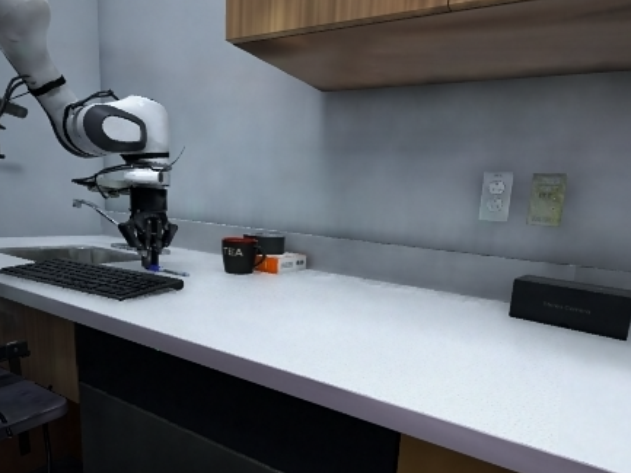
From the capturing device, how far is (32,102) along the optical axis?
5.600 feet

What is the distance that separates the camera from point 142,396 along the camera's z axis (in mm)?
646

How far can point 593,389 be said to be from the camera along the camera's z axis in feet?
1.375

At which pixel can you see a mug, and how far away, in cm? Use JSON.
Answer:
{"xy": [232, 248], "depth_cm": 103.0}

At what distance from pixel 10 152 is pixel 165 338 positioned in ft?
4.987

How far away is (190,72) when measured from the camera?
145.7 cm

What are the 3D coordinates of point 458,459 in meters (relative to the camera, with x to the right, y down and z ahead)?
(0.143, 0.222, 0.362)

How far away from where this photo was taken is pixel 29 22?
2.540ft

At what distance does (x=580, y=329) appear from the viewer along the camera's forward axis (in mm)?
655

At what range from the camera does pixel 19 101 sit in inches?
66.91

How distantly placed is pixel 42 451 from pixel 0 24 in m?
1.518

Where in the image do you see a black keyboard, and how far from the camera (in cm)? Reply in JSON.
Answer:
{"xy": [77, 277], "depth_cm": 84.2}

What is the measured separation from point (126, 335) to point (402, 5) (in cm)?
65.6

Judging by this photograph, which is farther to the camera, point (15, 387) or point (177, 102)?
point (177, 102)

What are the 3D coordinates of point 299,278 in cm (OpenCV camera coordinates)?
(-3.2, 11.5, 103.5)

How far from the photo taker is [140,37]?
159.0 centimetres

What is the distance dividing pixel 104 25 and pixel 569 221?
1741 millimetres

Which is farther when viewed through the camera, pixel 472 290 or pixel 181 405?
pixel 472 290

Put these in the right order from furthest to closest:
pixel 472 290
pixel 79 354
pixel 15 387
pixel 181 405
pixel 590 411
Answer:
pixel 472 290
pixel 79 354
pixel 15 387
pixel 181 405
pixel 590 411
